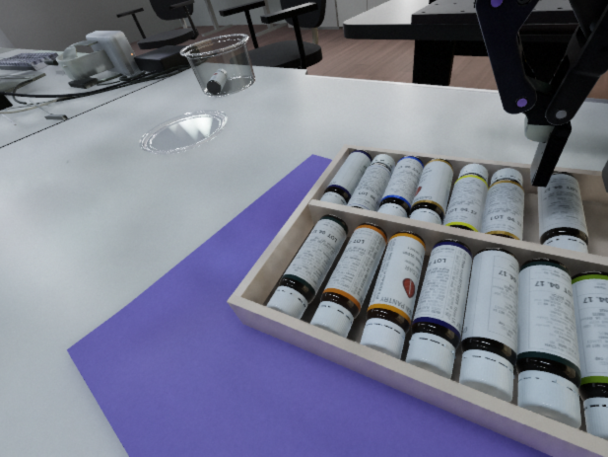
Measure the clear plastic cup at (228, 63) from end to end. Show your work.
Actual size ~ 9.7 cm
Opposite edges: (194, 73), (250, 58)
Size in pixels = sqrt((250 - 194)**2 + (73 - 58)**2) = 58 px
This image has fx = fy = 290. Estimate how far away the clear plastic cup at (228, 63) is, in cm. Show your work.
Depth = focal length * actual size / size in pixels = 290 * 9.7 / 58 = 48.5 cm
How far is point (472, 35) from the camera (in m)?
0.425
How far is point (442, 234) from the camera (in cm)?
18.4
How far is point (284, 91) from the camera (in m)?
0.494
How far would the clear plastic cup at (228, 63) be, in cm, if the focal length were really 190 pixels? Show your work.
Depth = focal length * actual size / size in pixels = 190 * 9.7 / 58 = 31.8 cm
